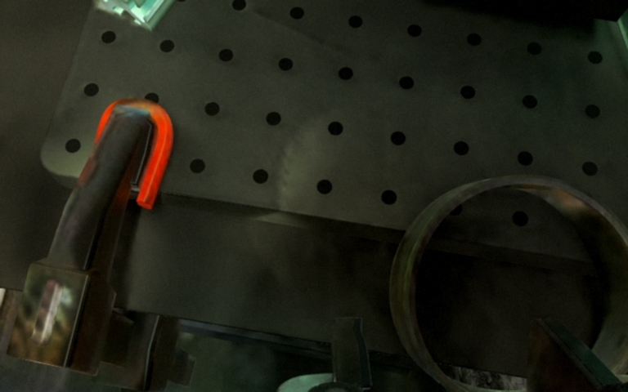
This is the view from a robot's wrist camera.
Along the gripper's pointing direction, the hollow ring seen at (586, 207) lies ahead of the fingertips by 0.061 m.
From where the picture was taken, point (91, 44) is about 0.269 m away.
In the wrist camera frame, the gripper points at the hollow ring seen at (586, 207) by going up.
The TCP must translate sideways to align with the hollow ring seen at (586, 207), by 0.061 m to the right.
